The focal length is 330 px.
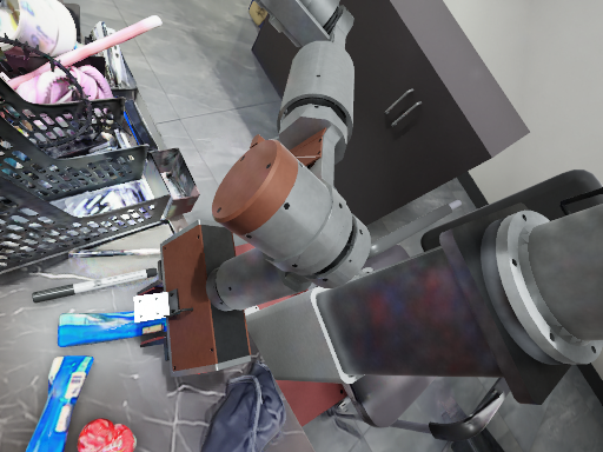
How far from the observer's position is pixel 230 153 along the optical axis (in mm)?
1564

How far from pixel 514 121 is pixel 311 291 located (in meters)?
1.38

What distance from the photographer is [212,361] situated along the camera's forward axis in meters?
0.31

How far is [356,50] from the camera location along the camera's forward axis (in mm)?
1409

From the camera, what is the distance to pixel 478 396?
1788 mm

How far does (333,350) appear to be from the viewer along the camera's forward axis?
0.47 metres

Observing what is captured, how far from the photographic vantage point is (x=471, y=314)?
29.3cm

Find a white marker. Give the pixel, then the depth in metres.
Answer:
(125, 278), 0.466 metres

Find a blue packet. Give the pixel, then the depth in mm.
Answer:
[125,326], 439 mm

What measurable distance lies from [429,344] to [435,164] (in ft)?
3.79

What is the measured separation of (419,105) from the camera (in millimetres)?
1301

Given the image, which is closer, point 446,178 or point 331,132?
point 331,132

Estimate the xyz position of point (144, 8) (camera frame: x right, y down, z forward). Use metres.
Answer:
(-0.773, -1.069, 1.620)

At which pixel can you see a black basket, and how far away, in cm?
(45,213), 33.8 cm

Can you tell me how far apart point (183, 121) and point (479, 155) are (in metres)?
1.25

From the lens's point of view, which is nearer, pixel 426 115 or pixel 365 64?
pixel 426 115

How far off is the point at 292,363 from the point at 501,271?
40.4 cm

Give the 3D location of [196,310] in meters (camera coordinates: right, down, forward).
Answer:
(-0.107, 0.086, 0.335)

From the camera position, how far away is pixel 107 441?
391 millimetres

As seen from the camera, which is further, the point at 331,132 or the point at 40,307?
the point at 40,307
